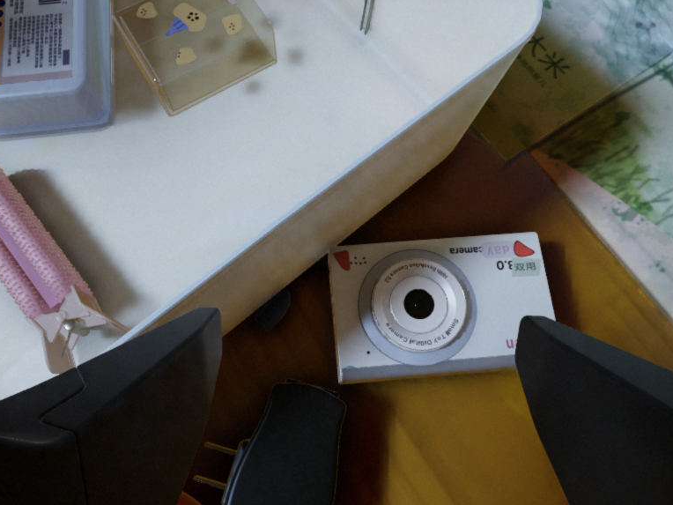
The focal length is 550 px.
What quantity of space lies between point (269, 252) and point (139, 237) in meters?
0.101

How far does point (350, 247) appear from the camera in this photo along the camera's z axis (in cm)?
23.4

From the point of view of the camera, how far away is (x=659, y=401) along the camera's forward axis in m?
0.069

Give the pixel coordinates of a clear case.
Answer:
(180, 44)

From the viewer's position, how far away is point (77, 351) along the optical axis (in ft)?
0.769

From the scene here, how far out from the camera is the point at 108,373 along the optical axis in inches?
2.83

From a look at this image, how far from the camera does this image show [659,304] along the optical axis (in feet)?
0.818

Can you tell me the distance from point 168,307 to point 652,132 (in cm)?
25.0

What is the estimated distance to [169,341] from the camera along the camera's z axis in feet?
0.279

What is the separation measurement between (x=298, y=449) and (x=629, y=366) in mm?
147

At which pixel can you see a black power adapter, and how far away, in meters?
(303,431), 0.206 meters

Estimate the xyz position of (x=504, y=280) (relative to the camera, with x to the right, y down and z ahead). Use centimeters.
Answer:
(7.0, 1.2, 23.1)

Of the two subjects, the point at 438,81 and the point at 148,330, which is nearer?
the point at 148,330

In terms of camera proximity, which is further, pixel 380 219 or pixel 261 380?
pixel 380 219

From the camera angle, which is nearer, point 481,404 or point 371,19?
point 481,404

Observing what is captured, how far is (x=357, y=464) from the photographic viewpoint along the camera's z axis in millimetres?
226

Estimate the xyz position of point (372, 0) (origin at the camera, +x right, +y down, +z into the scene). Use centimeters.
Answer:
(1.7, -12.0, 26.3)

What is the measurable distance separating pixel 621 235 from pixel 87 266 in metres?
0.245

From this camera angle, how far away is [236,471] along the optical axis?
202 mm
